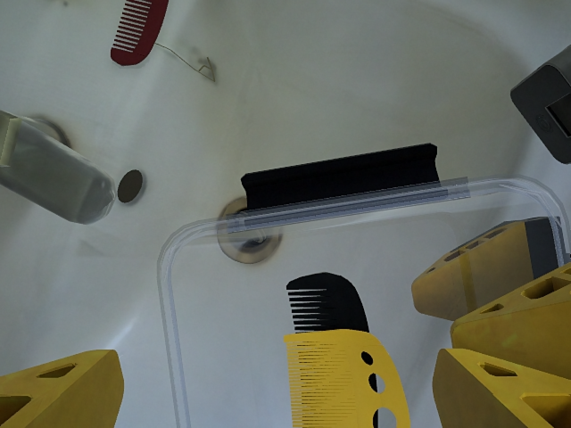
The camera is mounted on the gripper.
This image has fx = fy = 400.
**does the gripper's pointing line pass within 40 mm of the black comb at pixel 335,298
[A] Yes
[B] No**
B

**What distance along the pointing axis separates the jaws from the yellow comb at pixel 349,394?
[A] 290 mm
[B] 64 mm
[C] 137 mm
[D] 30 mm**
B

**Where do I need to move, side to side and up and down, to be pointing at the dark red comb at pixel 157,5?
[A] right 91 mm, up 79 mm
[B] left 91 mm, up 79 mm
[C] left 91 mm, down 79 mm
[D] right 91 mm, down 79 mm**
B

**quick check: the yellow comb at pixel 349,394 left or right of the tool tip
[A] right
[B] left**
A

